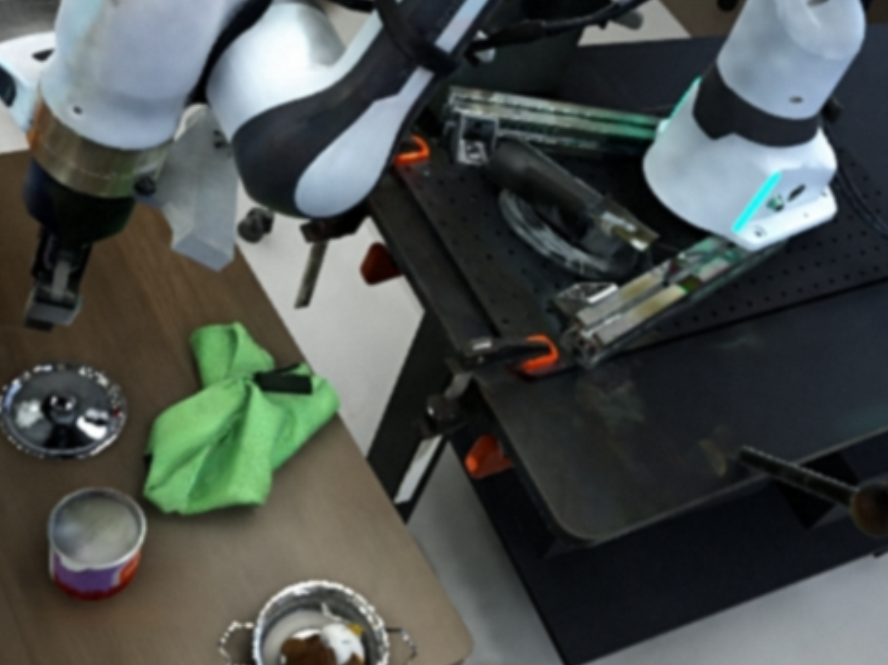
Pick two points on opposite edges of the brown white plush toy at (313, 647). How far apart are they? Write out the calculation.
True size ≈ 6.3 cm
Edges: (281, 644), (363, 652)
Size in the image = √((363 - 281)² + (652 - 644)²) = 82 px
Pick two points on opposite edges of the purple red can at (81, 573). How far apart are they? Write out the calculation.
True size ≈ 5.8 cm
Edges: (49, 572), (133, 575)
Size in the image = √((133 - 49)² + (575 - 572)²) = 84 px
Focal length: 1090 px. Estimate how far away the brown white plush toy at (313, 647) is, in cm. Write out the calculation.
Distance = focal length · true size / size in the image = 1090 · 6.3 / 82 = 83.7 cm
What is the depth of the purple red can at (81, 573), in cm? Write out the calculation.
Distance = focal length · true size / size in the image = 1090 · 5.8 / 84 = 75.3 cm
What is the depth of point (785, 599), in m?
1.91
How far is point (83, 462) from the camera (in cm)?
87.3
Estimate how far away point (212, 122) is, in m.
0.80
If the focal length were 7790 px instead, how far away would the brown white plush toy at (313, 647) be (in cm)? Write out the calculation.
Distance = focal length · true size / size in the image = 7790 · 6.3 / 82 = 598.5 cm
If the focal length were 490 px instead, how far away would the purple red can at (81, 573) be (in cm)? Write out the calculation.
Distance = focal length · true size / size in the image = 490 · 5.8 / 84 = 33.8 cm
